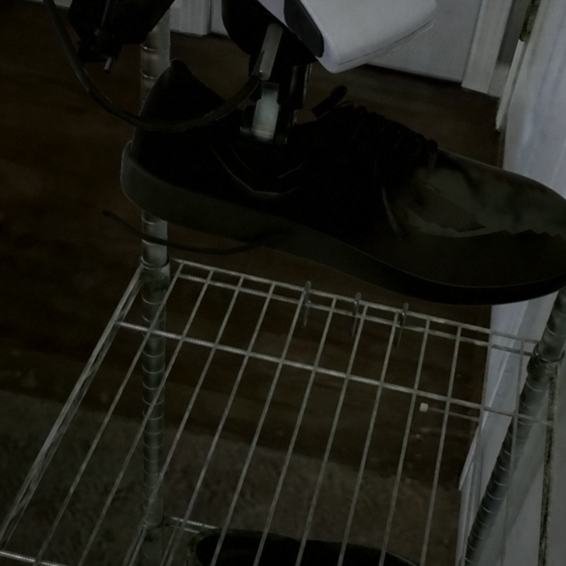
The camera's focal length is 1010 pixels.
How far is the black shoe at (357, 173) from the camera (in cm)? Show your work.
True span ≈ 10.9 cm
Opposite edges: (337, 270), (370, 112)
Span in the image = sqrt((370 - 337)^2 + (270 - 112)^2) = 161 px
Distance = focal length * true span / span in the image = 1010 * 10.9 / 161 = 68.4 cm
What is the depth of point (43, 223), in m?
1.842
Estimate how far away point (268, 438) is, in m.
1.560
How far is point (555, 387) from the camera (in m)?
0.911
